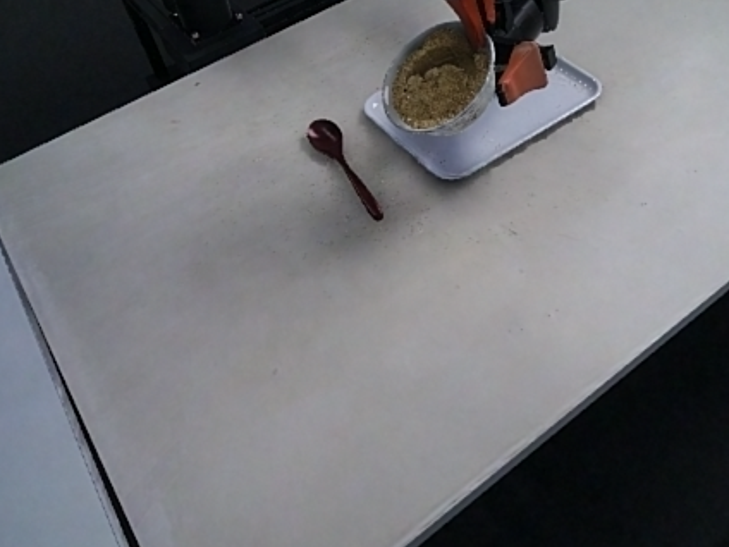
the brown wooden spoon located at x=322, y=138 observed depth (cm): 82.4
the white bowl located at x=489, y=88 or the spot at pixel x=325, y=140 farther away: spot at pixel x=325, y=140
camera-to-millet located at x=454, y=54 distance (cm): 67.8
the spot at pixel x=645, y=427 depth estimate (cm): 131.7
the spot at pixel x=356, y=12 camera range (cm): 99.2
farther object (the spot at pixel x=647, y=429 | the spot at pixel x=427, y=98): spot at pixel x=647, y=429
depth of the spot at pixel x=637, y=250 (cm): 66.6
